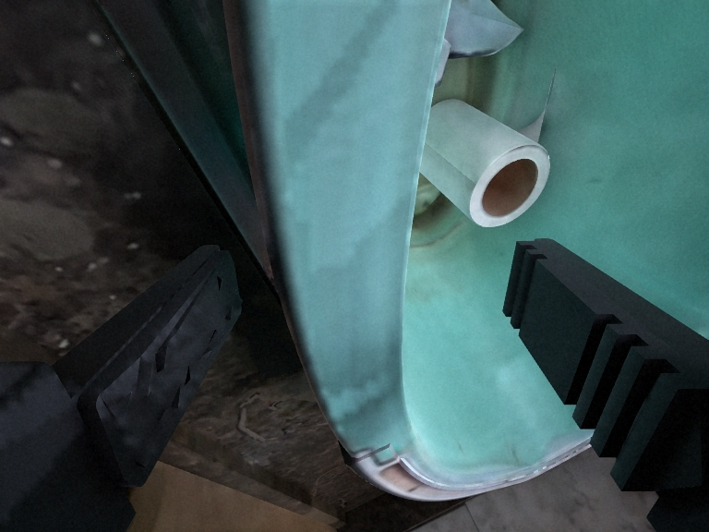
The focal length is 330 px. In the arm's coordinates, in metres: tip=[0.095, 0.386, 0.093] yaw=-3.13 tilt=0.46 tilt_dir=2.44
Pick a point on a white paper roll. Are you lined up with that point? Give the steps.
White paper roll: pixel (460, 165)
Spot straight below the gripper: (316, 177)
Error right in the image ≈ 0.129 m
Error up in the image ≈ -0.070 m (measured in the arm's xy plane; from this camera angle, the point appears above the landing spot)
Image right, in the arm's axes = (cos(yaw), sin(yaw)) = (cos(-3.13), sin(-3.13)) = (-1.000, -0.012)
Image up, in the arm's axes = (-sin(yaw), cos(yaw)) = (0.012, -1.000)
Move = error right · image right + error up · image up = 0.129 · (-1.000, -0.012) + (-0.070) · (0.012, -1.000) = (-0.130, 0.068) m
Target = tip + move = (0.095, 0.386) + (-0.130, 0.068) = (-0.035, 0.454) m
Distance to move = √((-0.130)² + 0.068²) = 0.147 m
Lined up (within 0.02 m)? 0.147 ≥ 0.02, so no
